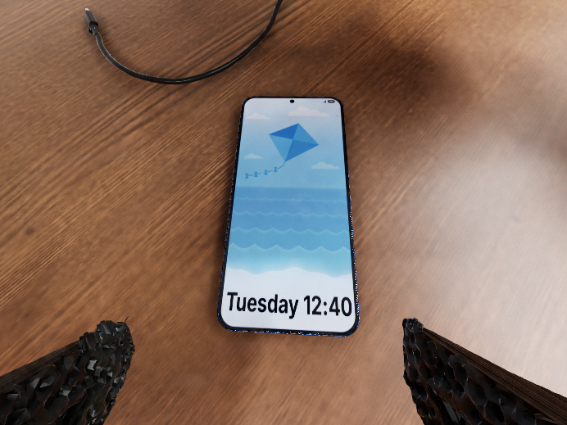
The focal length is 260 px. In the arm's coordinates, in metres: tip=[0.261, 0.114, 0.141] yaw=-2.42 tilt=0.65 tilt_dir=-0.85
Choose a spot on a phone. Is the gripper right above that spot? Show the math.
Phone: pixel (296, 243)
Where the gripper would land: (269, 326)
Error right in the image ≈ 0.015 m
Error up in the image ≈ 0.043 m
Image right, in the arm's axes = (cos(yaw), sin(yaw)) = (cos(-2.42), sin(-2.42)) = (-0.751, -0.661)
Image up, in the arm's axes = (-sin(yaw), cos(yaw)) = (0.661, -0.751)
Move = error right × image right + error up × image up = 0.015 × (-0.751, -0.661) + 0.043 × (0.661, -0.751) = (0.017, -0.042) m
New position = tip + move = (0.261, 0.114) + (0.017, -0.042) = (0.278, 0.072) m
Length of the move = √(0.017² + (-0.042)²) = 0.045 m
Lined up (within 0.02 m)? 0.045 ≥ 0.02, so no
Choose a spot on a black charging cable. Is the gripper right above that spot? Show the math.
Black charging cable: pixel (219, 69)
Where the gripper would land: (269, 326)
Error right in the image ≈ -0.040 m
Error up in the image ≈ 0.177 m
Image right, in the arm's axes = (cos(yaw), sin(yaw)) = (cos(-2.42), sin(-2.42)) = (-0.751, -0.661)
Image up, in the arm's axes = (-sin(yaw), cos(yaw)) = (0.661, -0.751)
Move = error right × image right + error up × image up = -0.040 × (-0.751, -0.661) + 0.177 × (0.661, -0.751) = (0.147, -0.106) m
New position = tip + move = (0.261, 0.114) + (0.147, -0.106) = (0.408, 0.008) m
Length of the move = √(0.147² + (-0.106)²) = 0.181 m
Lined up (within 0.02 m)? 0.181 ≥ 0.02, so no
